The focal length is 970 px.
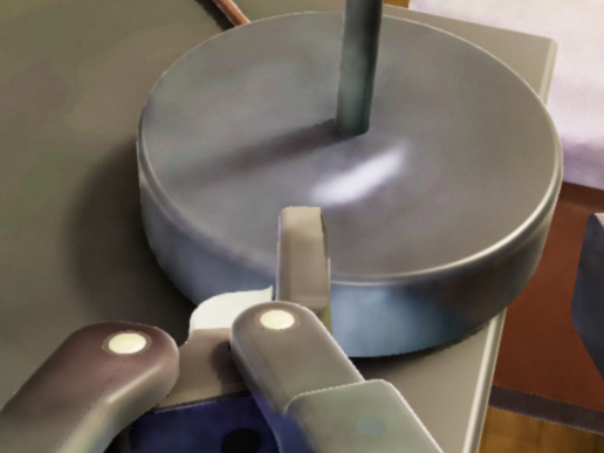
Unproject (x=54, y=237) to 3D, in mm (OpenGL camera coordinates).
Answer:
(-70, -3, -276)

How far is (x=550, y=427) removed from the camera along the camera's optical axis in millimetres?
1022

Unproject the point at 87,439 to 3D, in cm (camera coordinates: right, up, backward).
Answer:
(-2.3, -2.2, -10.2)

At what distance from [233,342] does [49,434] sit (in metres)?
0.029

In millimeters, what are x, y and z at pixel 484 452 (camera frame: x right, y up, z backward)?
(189, -235, -998)

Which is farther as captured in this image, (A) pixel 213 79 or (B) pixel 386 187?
(A) pixel 213 79

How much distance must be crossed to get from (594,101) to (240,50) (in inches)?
13.62

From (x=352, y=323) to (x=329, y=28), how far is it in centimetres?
10.7

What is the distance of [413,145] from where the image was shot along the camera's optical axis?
26.5 cm

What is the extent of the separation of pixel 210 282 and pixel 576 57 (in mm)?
383

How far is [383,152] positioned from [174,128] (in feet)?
0.187

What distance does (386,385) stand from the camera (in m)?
0.104

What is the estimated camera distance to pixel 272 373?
11.3 centimetres

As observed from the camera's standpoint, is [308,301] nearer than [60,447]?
No

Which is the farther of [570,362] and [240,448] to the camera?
[570,362]

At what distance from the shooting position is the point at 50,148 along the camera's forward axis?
0.994 ft

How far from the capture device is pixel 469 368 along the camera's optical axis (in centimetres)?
24.8

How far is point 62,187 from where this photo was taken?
0.291 m

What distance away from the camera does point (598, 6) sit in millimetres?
538

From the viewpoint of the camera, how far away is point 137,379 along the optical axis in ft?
0.367

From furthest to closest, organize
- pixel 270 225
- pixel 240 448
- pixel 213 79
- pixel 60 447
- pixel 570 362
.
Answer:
pixel 570 362 > pixel 213 79 > pixel 270 225 > pixel 240 448 > pixel 60 447

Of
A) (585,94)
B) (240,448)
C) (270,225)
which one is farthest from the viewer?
(585,94)

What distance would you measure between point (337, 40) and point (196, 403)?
19.8 centimetres
